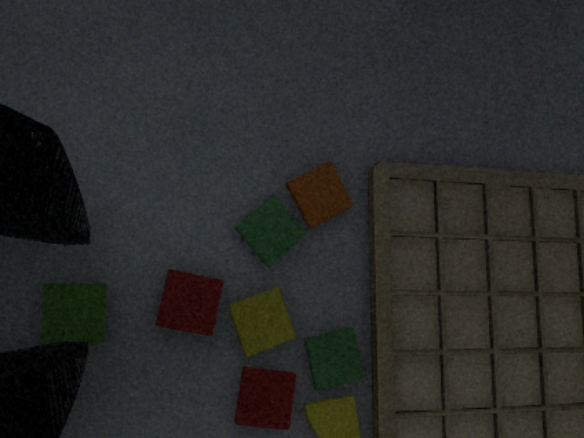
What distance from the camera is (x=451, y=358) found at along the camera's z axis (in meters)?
0.285

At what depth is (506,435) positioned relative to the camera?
28.8cm

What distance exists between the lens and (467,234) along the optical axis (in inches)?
11.58

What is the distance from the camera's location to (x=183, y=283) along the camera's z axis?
25.2 centimetres

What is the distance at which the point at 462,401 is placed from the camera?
28.4 centimetres

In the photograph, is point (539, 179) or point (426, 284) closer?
point (426, 284)

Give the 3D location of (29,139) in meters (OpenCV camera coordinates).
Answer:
(-0.067, -0.020, 0.145)

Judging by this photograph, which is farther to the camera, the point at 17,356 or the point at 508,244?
the point at 508,244

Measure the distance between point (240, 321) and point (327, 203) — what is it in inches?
2.77

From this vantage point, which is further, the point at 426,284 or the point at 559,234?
the point at 559,234

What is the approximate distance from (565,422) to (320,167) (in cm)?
18.5

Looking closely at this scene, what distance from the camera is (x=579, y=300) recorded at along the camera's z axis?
31.2 cm

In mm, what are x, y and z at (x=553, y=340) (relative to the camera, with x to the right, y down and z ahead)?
(138, 64, 304)

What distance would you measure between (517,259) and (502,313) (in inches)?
1.19

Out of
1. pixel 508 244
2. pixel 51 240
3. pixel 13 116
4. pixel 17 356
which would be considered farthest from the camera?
pixel 508 244

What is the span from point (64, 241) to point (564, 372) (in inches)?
10.17

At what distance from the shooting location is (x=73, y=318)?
0.236 meters

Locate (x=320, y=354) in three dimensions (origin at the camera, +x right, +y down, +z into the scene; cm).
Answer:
(1.3, 6.3, 26.6)

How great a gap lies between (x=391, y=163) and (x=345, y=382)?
0.109m

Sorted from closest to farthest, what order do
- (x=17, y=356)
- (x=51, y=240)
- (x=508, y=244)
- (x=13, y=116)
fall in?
(x=13, y=116)
(x=17, y=356)
(x=51, y=240)
(x=508, y=244)

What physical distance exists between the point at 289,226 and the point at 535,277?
13.7 cm

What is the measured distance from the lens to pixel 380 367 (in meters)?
0.271

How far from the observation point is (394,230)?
28.2 centimetres
